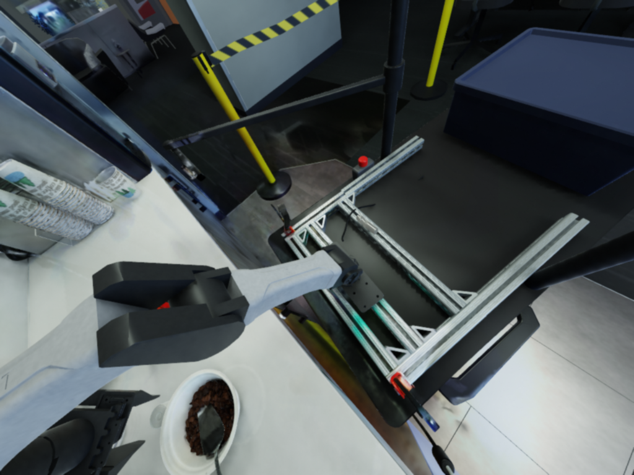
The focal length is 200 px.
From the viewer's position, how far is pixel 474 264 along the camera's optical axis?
0.516m

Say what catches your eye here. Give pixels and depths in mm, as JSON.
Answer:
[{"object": "metal serving utensil", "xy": [215, 427], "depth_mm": 369}, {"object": "single paper cup", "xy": [122, 185], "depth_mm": 773}, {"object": "white bowl", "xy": [193, 464], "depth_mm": 343}]

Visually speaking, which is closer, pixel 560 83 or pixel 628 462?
pixel 560 83

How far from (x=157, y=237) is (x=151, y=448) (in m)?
0.568

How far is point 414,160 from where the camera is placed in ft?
2.356

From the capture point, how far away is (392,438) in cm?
46.1

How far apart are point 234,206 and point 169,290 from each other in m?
1.857

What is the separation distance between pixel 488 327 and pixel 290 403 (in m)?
0.463

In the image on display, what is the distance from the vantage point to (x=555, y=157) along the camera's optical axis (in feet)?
1.742

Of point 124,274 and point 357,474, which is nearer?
point 124,274

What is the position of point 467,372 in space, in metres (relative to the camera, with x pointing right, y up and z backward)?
(0.325, -0.292, -0.425)

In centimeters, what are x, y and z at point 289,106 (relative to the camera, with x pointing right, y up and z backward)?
(-7.6, 36.2, -54.4)

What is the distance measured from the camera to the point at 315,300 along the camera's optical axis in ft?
1.850

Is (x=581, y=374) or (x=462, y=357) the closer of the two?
(x=462, y=357)

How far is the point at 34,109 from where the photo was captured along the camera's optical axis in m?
0.615

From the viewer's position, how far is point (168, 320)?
170 millimetres

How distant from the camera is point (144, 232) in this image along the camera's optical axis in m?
0.720

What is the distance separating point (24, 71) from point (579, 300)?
240.1 cm
